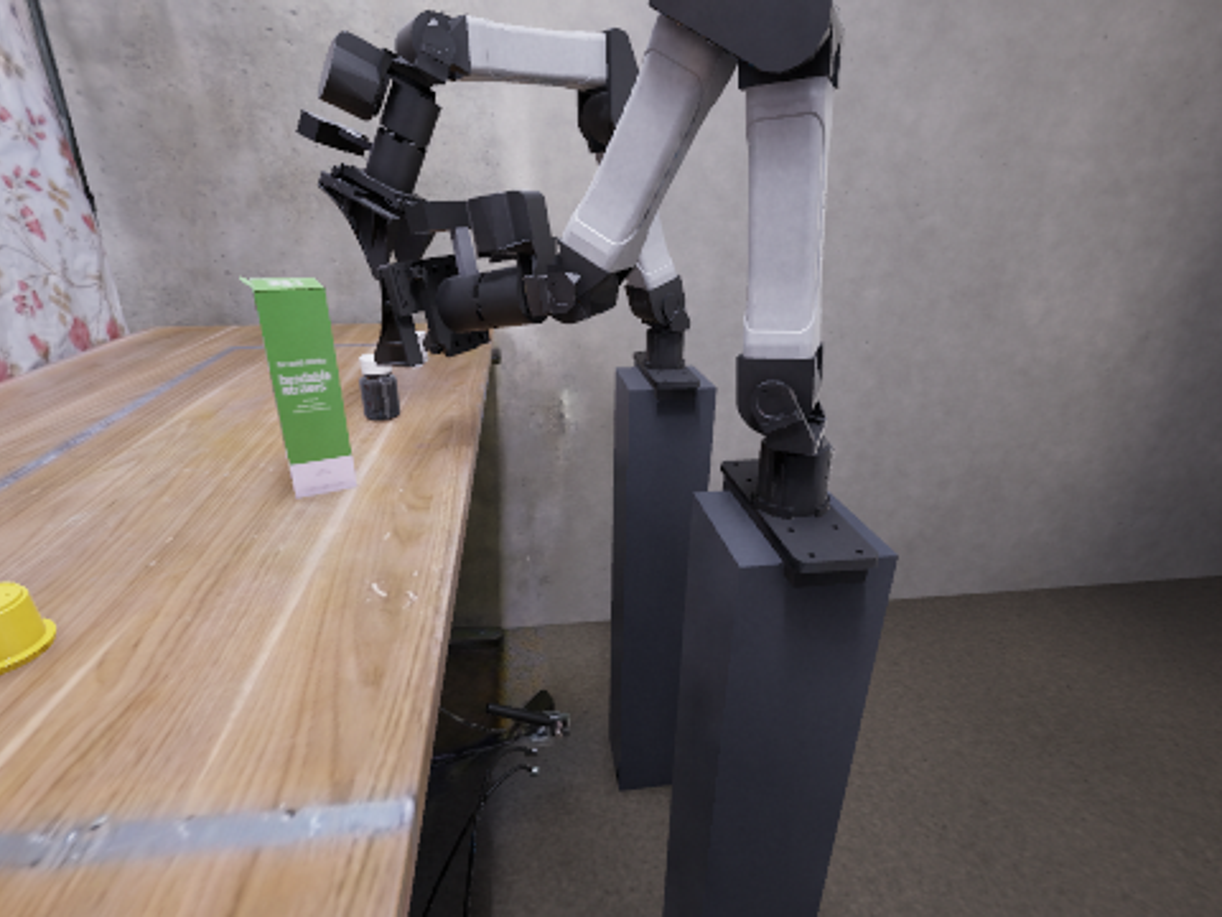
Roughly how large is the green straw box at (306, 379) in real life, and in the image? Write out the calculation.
Actual span ≈ 20.6 cm
Edges: (280, 277), (335, 491)
Span in pixels = √((335 - 280)² + (491 - 277)²) = 221 px
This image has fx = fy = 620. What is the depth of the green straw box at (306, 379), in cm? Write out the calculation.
Depth = focal length × actual span / span in pixels = 620 × 20.6 / 221 = 57.8 cm
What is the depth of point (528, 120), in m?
1.319
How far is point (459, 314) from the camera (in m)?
0.623
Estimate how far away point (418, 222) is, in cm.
58.4
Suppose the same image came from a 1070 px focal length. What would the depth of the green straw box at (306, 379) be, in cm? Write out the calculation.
Depth = focal length × actual span / span in pixels = 1070 × 20.6 / 221 = 99.7 cm
